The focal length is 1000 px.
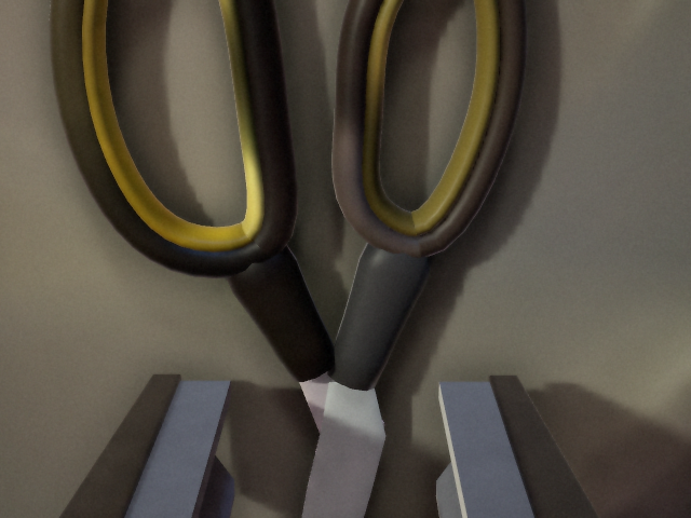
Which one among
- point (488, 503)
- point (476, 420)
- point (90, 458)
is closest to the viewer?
point (488, 503)

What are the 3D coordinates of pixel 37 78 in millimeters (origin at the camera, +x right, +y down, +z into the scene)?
(-43, -25, 141)

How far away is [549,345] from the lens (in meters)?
0.159

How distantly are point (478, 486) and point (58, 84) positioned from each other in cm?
7.5

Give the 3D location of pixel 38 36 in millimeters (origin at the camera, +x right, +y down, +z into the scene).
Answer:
(-43, -31, 138)

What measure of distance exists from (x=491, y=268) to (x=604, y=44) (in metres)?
0.037

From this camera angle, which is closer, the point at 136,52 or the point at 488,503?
the point at 488,503

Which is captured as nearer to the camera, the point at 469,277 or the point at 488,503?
the point at 488,503

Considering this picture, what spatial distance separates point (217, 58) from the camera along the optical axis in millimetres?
140

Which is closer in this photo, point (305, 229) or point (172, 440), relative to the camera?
point (172, 440)

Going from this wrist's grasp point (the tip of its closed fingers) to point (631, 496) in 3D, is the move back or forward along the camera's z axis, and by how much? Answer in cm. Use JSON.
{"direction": "forward", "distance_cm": 1.9}

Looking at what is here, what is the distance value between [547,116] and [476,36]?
0.016 meters

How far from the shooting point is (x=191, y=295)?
0.505ft

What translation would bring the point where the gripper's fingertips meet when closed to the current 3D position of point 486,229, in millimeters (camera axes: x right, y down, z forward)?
(23, -32, 0)

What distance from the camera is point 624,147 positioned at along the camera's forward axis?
0.147 m

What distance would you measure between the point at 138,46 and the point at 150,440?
2.14 inches

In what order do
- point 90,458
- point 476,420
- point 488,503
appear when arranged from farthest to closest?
point 90,458 > point 476,420 > point 488,503

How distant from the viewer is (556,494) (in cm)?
11.5

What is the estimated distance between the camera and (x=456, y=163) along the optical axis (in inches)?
5.53

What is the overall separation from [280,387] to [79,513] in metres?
0.053

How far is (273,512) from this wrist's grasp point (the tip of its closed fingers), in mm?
27

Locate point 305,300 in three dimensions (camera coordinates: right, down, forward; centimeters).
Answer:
(-0.6, 0.6, 14.7)

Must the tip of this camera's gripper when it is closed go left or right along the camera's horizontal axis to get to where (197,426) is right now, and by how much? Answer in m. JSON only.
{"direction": "left", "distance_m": 0.018}

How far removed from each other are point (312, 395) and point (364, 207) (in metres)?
0.033

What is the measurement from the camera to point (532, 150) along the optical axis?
14.7 cm

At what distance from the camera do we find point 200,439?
0.130m

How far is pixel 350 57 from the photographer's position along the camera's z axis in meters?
0.133
